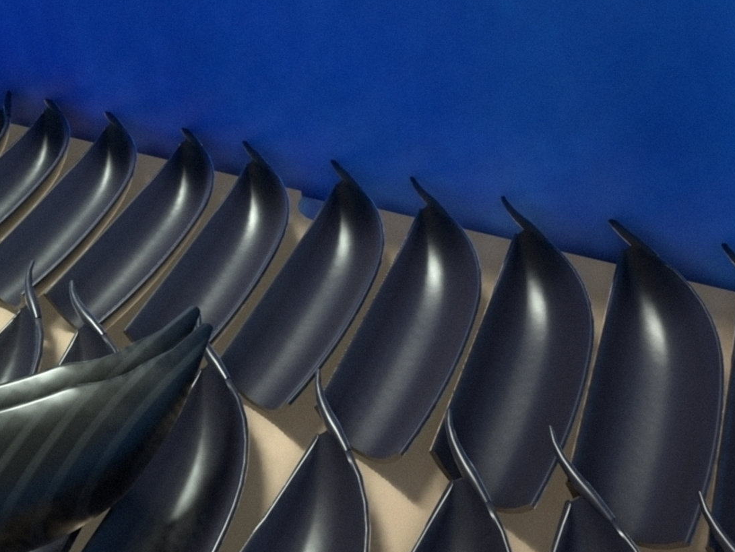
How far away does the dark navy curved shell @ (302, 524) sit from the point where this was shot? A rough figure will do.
19 centimetres.

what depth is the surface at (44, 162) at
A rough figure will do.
32 centimetres.

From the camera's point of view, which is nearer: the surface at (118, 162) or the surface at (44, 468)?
The surface at (44, 468).

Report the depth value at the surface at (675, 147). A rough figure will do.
22 centimetres.

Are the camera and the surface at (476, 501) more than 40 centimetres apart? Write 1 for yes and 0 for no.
0

